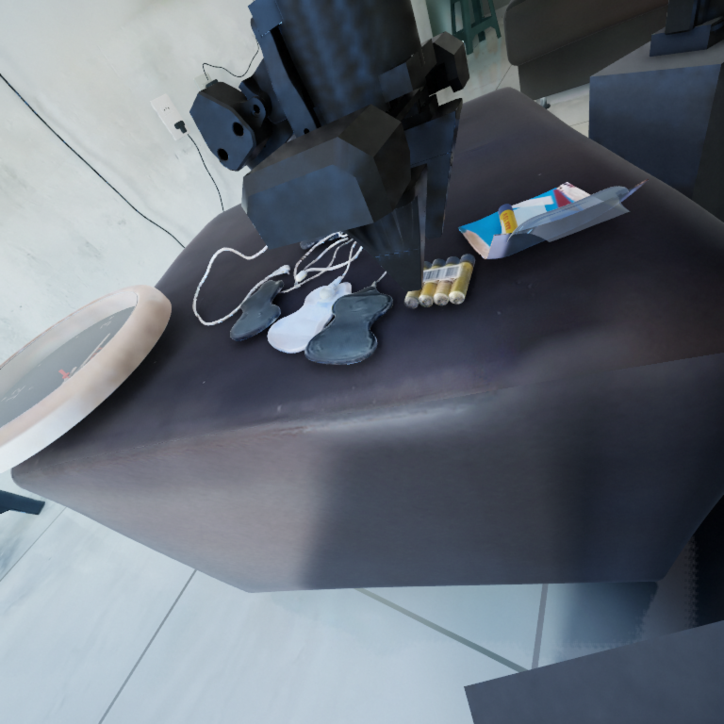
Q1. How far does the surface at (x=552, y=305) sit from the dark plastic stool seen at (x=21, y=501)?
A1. 1.454 m

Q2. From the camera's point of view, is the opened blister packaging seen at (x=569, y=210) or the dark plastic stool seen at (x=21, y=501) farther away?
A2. the dark plastic stool

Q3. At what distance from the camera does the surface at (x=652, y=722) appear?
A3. 0.091 m

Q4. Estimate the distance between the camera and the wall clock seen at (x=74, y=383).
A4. 0.284 m

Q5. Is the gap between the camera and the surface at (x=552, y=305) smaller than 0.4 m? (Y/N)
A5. Y

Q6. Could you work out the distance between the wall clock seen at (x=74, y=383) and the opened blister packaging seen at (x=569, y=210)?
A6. 0.364 m

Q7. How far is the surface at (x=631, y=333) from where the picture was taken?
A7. 0.184 m

